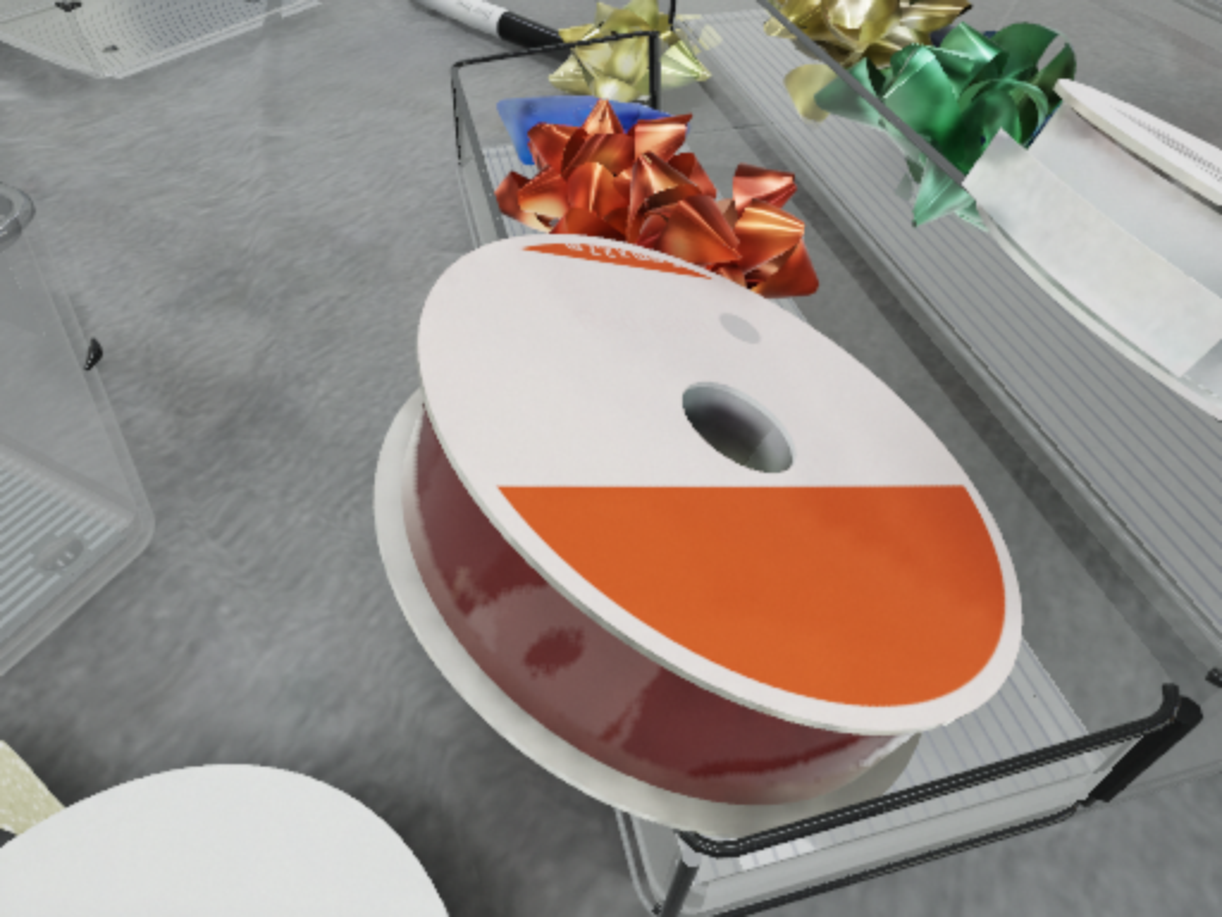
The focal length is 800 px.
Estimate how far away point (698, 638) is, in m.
0.086
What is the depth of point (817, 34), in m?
0.216
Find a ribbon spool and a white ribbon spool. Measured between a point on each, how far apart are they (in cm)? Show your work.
Ribbon spool: at (576, 543), depth ~ 8.8 cm
White ribbon spool: at (1111, 244), depth ~ 9.9 cm
Gap in the image plane ~ 7.5 cm
Depth gap = 9.9 - 8.8 = 1.1 cm
Distance = sqrt(gap in the image plane**2 + depth gap**2) = sqrt(7.5**2 + 1.1**2) = 7.6 cm
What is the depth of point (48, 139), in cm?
29.6
